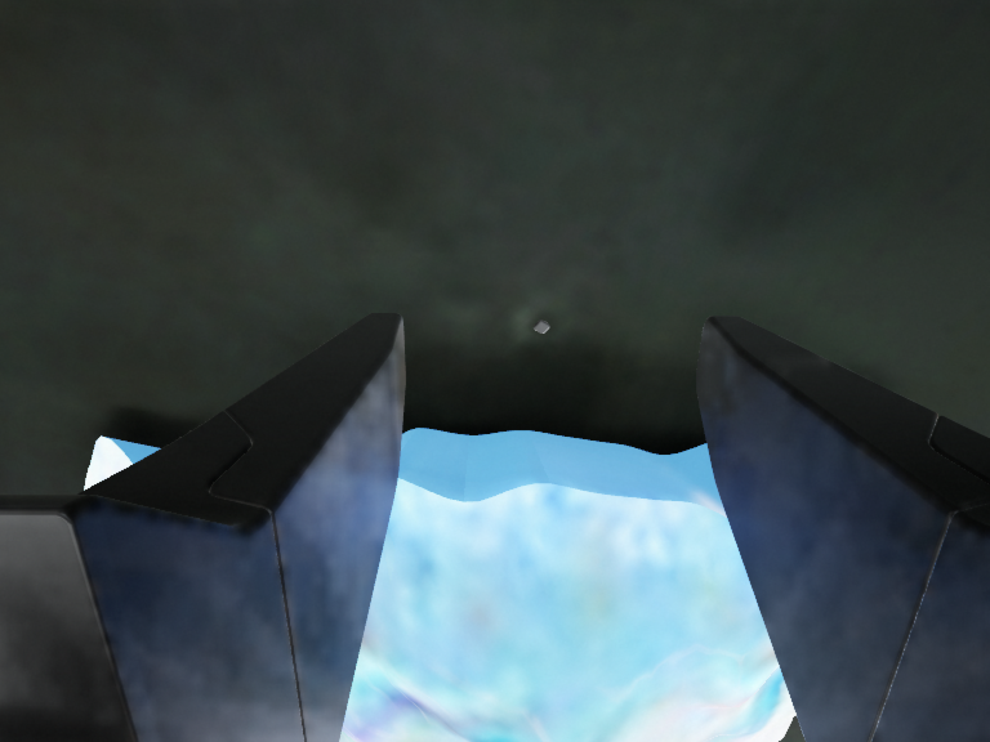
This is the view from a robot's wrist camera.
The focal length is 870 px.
Sideways move to line up with the point at (968, 79), please. (in cm) -> right by 5.2
Is the point at (709, 231) at a distance of less than 2 centimeters from the tips of the gripper fingers? Write 1 for yes and 0 for no. -> 0
left or right to line up w/ the point at (190, 296)? -> left
I need the approach-axis distance from the fingertips to the point at (190, 296). (in cm) Leave out the unit. -> 2.0
